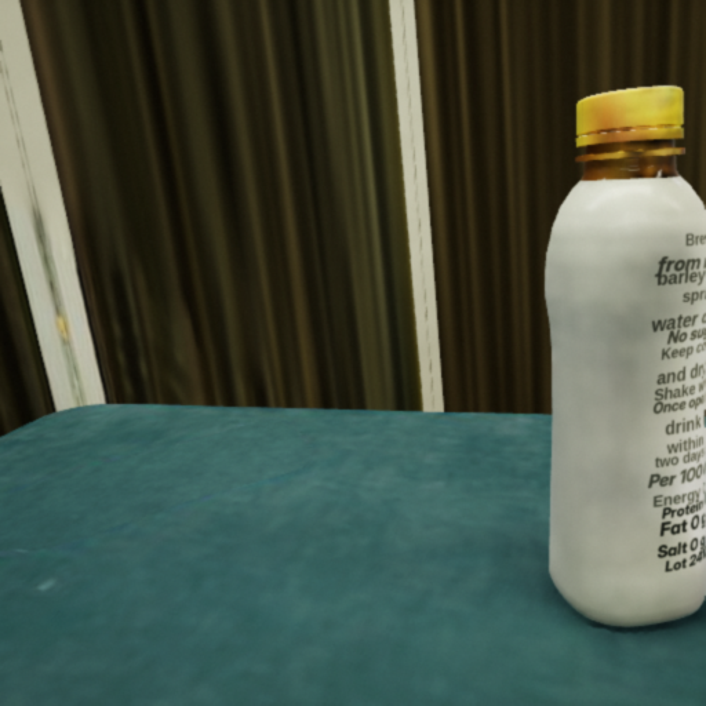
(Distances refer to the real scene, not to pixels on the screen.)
| measured distance point x=663, y=392 to point x=280, y=182 | 70 cm |
| measured distance point x=516, y=310 to point x=519, y=286 | 4 cm |
| measured distance point x=628, y=247 to point x=658, y=503 | 11 cm |
